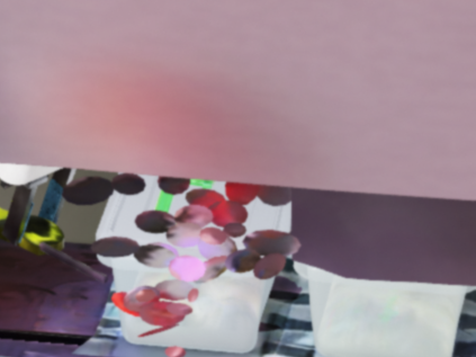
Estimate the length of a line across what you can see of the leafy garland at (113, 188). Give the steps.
Actual span ≈ 6.6 cm
Endpoints: (61, 193), (146, 185)
Apparent span = √((146 - 61)² + (193 - 185)²) = 85 px
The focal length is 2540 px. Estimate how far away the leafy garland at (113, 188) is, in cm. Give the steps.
Depth = focal length × actual span / apparent span = 2540 × 6.6 / 85 = 197.2 cm
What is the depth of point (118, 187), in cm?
193.9
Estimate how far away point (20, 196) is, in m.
2.491
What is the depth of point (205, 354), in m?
2.551
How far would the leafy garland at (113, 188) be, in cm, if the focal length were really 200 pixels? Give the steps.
Depth = focal length × actual span / apparent span = 200 × 6.6 / 85 = 15.5 cm
